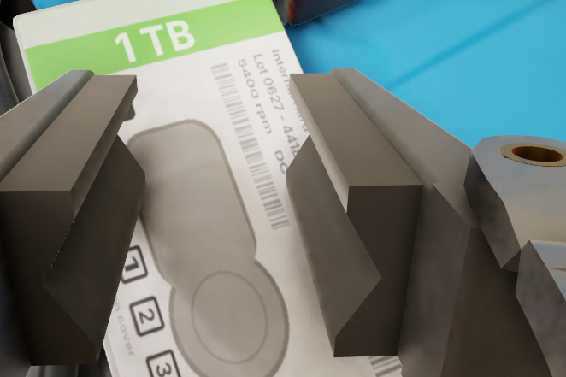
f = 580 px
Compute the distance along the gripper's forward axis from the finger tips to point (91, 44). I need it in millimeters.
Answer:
~29 mm
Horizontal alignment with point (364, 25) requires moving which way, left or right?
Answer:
right
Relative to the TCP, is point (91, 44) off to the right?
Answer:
no
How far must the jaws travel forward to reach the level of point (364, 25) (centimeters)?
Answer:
~4.5 cm
